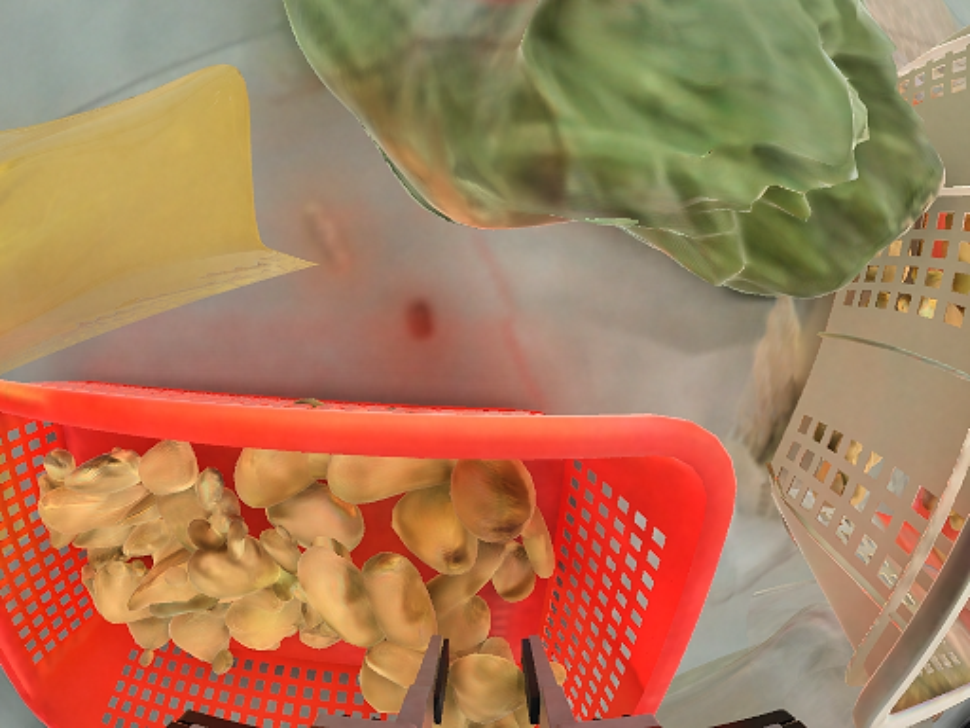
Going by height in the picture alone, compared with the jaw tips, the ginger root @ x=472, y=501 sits higher.
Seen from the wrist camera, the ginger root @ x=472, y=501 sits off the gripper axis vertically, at 6.2 cm up.
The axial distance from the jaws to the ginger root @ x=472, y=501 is 1.0 cm.
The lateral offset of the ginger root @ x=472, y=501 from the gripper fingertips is 0.5 cm left.
